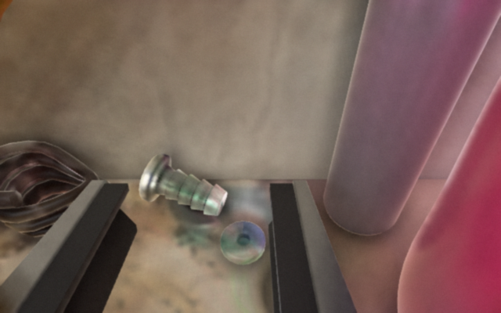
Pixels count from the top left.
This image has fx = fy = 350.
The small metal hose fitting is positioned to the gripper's left.
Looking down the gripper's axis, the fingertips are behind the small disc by 1 centimetre.
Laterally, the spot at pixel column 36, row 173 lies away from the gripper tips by 8 centimetres to the left.
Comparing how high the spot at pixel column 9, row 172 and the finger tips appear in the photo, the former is higher.
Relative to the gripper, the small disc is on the right.
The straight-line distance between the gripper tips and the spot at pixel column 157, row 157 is 4 centimetres.
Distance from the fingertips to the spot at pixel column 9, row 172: 9 centimetres.
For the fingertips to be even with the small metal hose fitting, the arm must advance 3 centimetres.
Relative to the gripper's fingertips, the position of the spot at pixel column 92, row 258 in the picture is lower.
